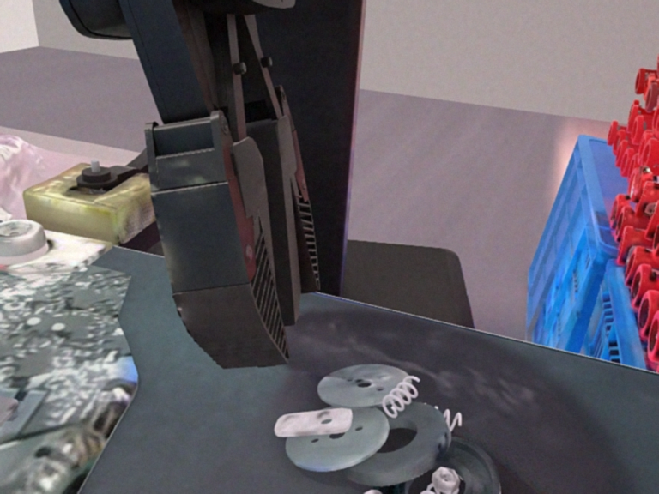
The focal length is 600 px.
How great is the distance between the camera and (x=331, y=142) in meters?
0.72

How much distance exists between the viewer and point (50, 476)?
230 mm

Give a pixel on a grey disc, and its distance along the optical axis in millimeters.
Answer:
(368, 441), 241 millimeters

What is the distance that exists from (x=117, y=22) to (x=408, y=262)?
35.77 inches

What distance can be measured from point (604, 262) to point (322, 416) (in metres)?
0.75

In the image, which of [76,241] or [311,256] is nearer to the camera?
[311,256]

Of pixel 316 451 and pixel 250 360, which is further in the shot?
pixel 316 451

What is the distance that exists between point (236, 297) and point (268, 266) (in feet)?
0.07

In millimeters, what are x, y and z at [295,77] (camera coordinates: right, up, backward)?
(-39, 196, -692)

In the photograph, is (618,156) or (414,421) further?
(618,156)

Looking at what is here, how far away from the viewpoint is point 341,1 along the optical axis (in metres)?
0.65

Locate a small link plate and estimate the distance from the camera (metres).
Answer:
[299,419], 0.263 metres

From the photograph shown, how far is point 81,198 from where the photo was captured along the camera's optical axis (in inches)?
16.19

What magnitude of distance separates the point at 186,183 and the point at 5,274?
0.797 feet

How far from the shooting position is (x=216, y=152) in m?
0.18

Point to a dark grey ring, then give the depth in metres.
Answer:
(414, 459), 0.225 metres

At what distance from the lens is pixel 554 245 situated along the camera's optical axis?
52.68 inches

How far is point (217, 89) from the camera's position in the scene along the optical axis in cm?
19.3

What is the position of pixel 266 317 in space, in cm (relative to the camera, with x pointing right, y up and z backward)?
(-2.0, -2.3, -19.5)

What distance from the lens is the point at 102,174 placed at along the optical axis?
0.42m
